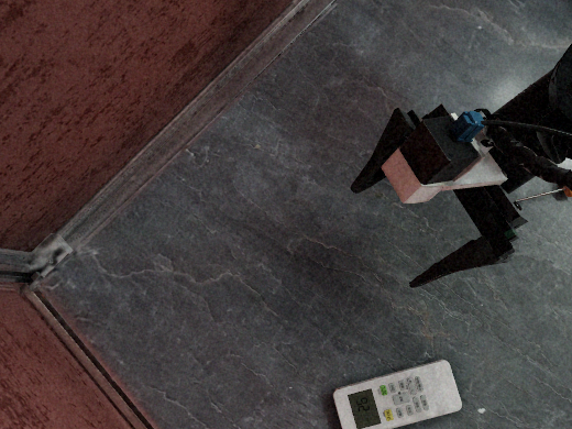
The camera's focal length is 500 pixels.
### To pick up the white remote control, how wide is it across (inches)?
2

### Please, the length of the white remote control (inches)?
5

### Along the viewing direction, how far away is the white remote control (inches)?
21

